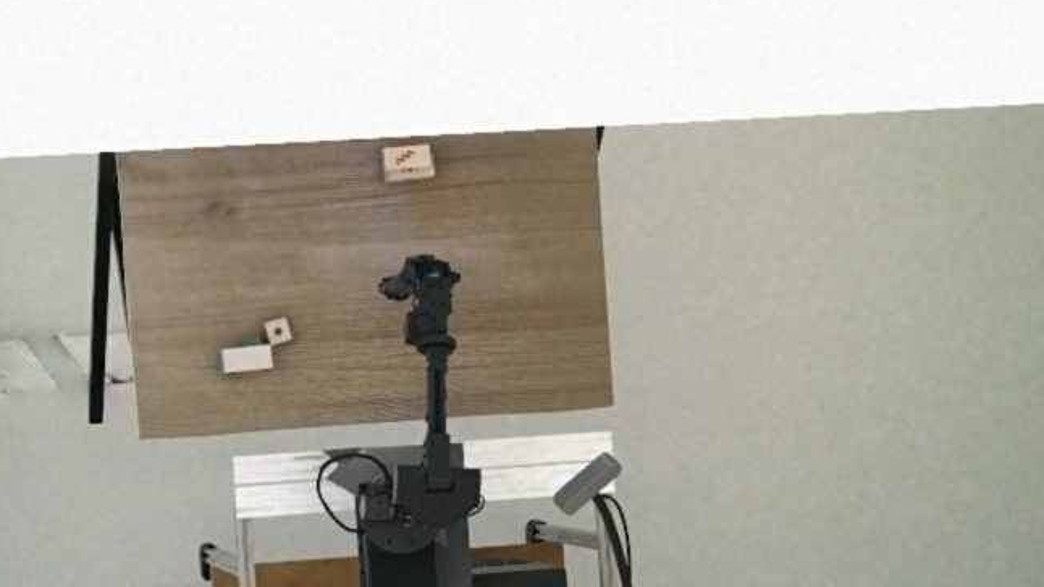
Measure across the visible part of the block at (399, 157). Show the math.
Real span ≈ 6.1 cm
Edges: (383, 159), (429, 155)
Apparent span = sqrt((429 - 383)^2 + (159 - 155)^2) = 46 px
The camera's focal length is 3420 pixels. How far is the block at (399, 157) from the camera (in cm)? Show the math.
Distance = focal length * real span / apparent span = 3420 * 6.1 / 46 = 453.5 cm
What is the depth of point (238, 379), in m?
4.41
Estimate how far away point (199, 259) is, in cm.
440.9
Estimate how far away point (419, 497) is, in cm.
405.9
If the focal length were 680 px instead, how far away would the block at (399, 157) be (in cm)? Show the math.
Distance = focal length * real span / apparent span = 680 * 6.1 / 46 = 90.2 cm
